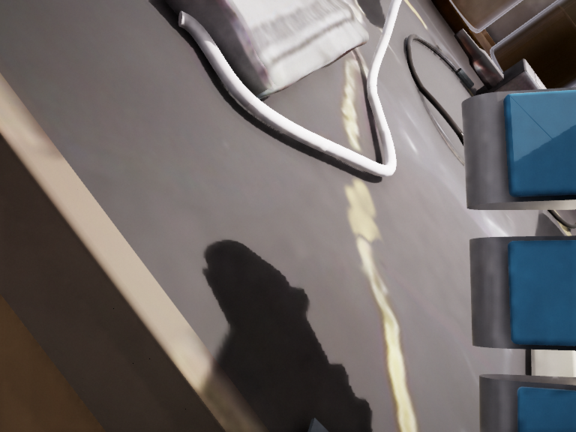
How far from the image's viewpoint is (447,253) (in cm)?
26.0

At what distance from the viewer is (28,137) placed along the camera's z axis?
4.79 inches

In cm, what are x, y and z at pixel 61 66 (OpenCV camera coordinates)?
(-5.2, -3.4, 14.0)

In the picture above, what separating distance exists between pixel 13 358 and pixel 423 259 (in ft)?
0.492

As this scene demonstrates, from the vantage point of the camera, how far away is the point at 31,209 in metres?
0.121

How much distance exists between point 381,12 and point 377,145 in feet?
0.551

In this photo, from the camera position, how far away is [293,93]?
0.228 metres

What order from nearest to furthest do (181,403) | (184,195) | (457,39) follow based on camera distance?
(181,403), (184,195), (457,39)

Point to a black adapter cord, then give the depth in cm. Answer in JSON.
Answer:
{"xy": [415, 79], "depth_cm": 36.6}

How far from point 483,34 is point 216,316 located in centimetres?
59.1

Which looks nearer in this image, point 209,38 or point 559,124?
point 559,124

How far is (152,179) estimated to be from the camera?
0.143 m

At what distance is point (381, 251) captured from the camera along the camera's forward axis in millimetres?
213

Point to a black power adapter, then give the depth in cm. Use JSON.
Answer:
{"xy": [511, 79], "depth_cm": 44.4}

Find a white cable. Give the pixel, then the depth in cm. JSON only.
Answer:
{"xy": [262, 110], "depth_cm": 19.0}

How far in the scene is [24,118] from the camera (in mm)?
123

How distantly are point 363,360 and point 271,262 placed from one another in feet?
0.126

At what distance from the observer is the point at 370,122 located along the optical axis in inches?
10.78

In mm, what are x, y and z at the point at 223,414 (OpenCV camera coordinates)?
(-13, 40, 122)

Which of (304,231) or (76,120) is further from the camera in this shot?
(304,231)
